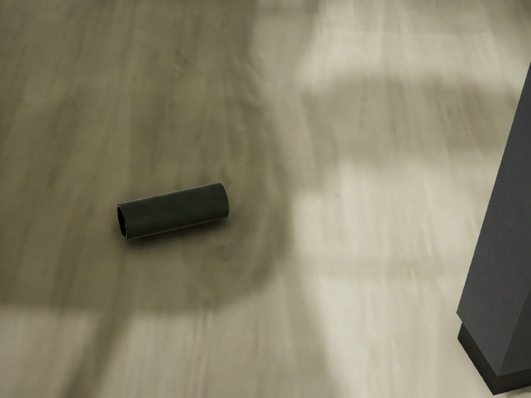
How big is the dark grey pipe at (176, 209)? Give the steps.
Real size ≈ 6.3 cm
Opposite edges: (118, 222), (228, 198)
Size in the image = √((228 − 118)² + (222 − 198)²) = 113 px
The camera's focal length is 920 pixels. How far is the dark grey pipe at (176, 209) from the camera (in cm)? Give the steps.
Depth = focal length × real size ÷ size in the image = 920 × 6.3 ÷ 113 = 51.3 cm
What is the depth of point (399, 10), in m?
0.736
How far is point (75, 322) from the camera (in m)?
0.470
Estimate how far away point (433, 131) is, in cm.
61.5
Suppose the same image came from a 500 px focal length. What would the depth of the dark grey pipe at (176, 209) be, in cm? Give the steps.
Depth = focal length × real size ÷ size in the image = 500 × 6.3 ÷ 113 = 27.9 cm
